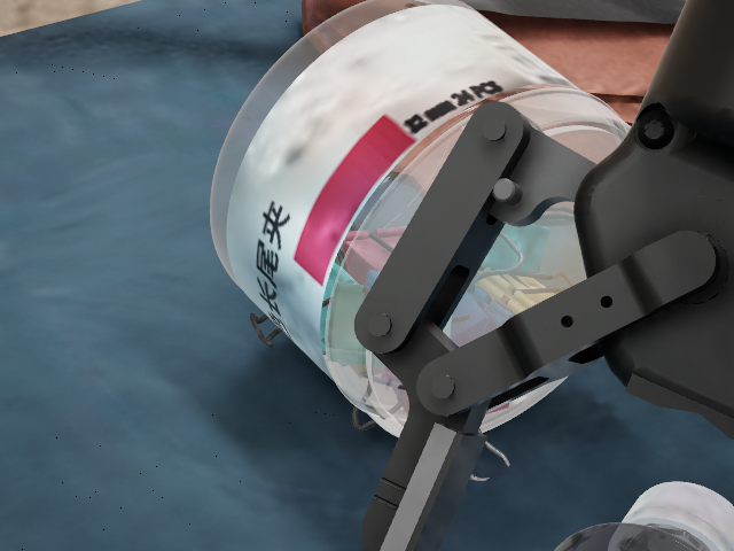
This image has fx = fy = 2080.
Need to know the nearer one: the surface at (x=491, y=196) or the surface at (x=548, y=29).
A: the surface at (x=548, y=29)
B: the surface at (x=491, y=196)
Answer:
B
With the surface at (x=513, y=123) as zero, what's the depth of the surface at (x=122, y=395)?
A: 21.0 centimetres
B: 12.1 centimetres
Answer:
B
What's the depth of the surface at (x=537, y=432) in this frame?
A: 57.1 centimetres
B: 118.1 centimetres
Answer:
A
Is the surface at (x=635, y=478) set back farther from the camera than the surface at (x=434, y=416)?
A: Yes
B: No
Answer:
A
How far is the surface at (x=434, y=416) to the surface at (x=122, y=395)?
A: 30.4 centimetres
B: 6.5 centimetres
C: 65.5 centimetres
D: 14.1 centimetres
Answer:
D
